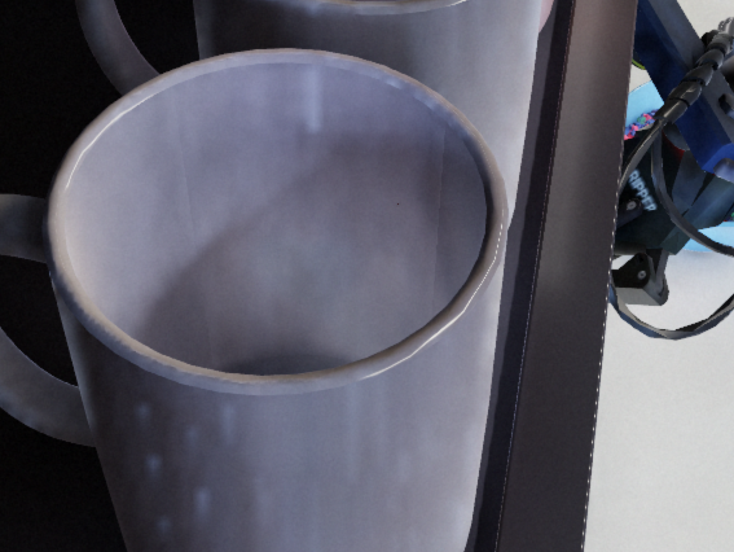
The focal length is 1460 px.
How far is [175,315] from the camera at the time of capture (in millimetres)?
313

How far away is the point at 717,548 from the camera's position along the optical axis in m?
1.033

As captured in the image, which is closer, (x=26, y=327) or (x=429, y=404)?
(x=429, y=404)

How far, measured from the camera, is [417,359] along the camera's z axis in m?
0.231

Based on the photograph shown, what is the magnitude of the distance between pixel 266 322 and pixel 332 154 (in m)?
0.056

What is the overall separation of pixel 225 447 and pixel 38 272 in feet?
0.488

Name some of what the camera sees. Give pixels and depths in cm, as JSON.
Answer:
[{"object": "mug", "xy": [268, 217], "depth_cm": 30.6}]

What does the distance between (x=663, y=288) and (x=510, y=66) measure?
1.794 feet

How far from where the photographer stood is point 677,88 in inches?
28.75

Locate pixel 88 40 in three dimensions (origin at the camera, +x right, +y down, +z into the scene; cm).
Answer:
(-6.7, -5.7, 35.4)

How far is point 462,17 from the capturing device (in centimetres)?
29.5

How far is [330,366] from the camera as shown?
1.119 feet

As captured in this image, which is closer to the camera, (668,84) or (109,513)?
(109,513)

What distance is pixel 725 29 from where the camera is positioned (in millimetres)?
1268

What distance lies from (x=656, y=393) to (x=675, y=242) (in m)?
0.297

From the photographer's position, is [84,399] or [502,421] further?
[502,421]

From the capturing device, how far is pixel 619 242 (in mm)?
859

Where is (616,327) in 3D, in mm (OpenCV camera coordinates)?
(199, 41, 1159)
